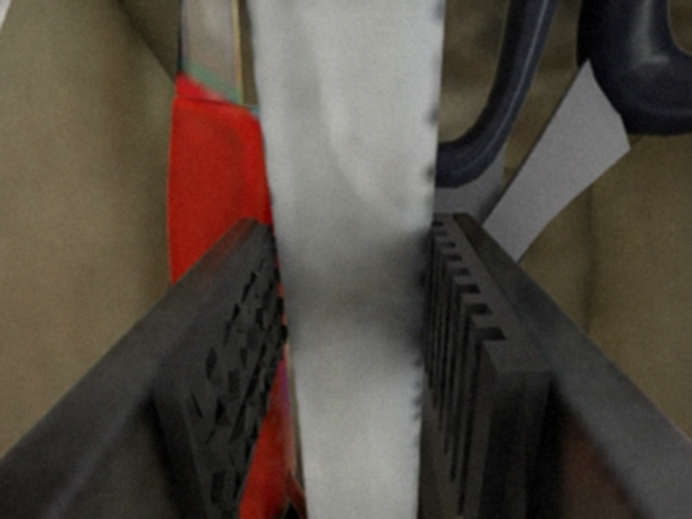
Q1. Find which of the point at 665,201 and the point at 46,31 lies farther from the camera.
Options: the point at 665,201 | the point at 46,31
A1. the point at 665,201

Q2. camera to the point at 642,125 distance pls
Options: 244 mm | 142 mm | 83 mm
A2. 83 mm

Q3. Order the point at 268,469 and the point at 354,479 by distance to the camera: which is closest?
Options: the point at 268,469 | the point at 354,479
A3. the point at 354,479

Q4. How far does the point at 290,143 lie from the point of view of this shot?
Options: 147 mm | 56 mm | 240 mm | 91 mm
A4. 56 mm

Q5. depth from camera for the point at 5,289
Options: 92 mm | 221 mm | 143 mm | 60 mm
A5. 92 mm

